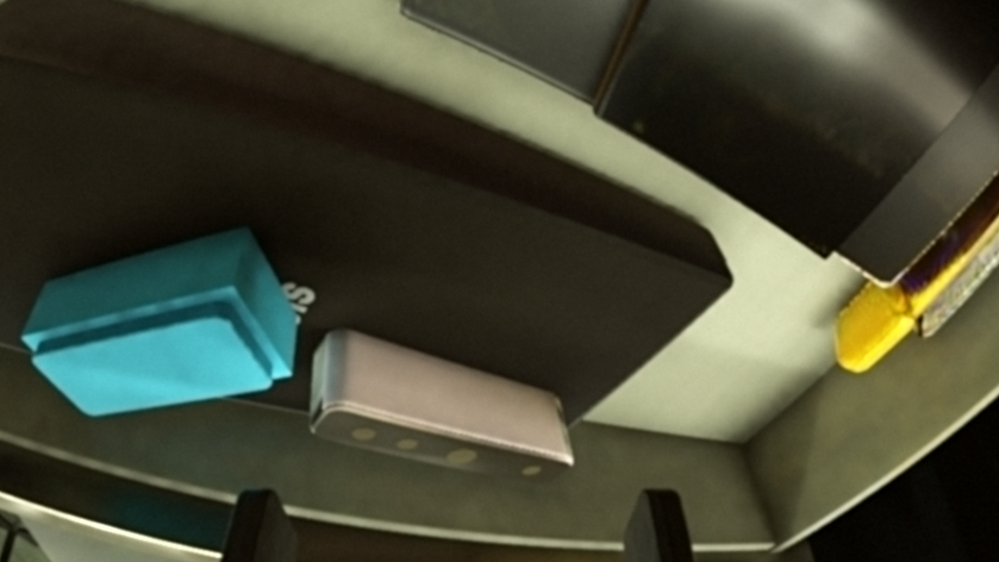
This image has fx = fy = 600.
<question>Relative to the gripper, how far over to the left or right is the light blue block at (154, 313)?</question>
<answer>left: 66 millimeters</answer>
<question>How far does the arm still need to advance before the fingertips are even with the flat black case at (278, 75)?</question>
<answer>roughly 65 millimeters</answer>
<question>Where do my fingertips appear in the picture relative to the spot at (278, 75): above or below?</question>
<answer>below</answer>
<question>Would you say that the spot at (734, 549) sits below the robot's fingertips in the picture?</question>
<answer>yes</answer>
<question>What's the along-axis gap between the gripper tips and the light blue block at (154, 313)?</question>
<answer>roughly 27 millimeters</answer>
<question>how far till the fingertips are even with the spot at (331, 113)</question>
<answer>roughly 57 millimeters</answer>
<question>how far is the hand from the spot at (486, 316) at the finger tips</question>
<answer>roughly 59 millimeters</answer>
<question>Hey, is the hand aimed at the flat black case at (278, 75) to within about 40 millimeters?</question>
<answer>no</answer>
